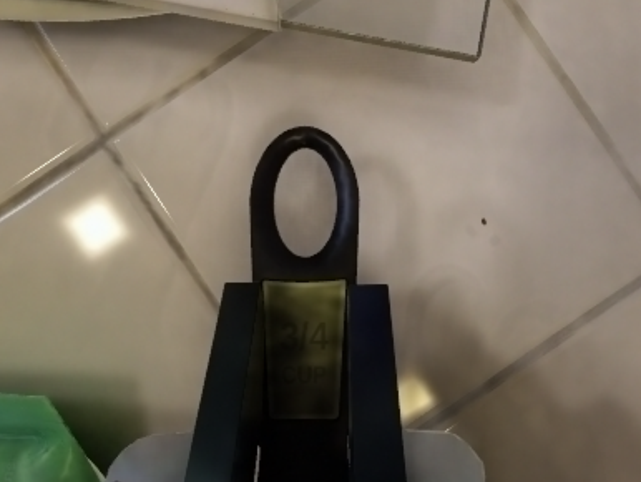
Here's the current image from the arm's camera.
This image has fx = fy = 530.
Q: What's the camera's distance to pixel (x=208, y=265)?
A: 0.143 m
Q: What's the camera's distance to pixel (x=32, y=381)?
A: 0.144 m
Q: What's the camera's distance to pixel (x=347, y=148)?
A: 0.141 m
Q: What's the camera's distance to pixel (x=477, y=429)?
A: 0.141 m
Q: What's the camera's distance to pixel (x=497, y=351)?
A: 0.141 m
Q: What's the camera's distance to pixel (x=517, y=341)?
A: 0.141 m
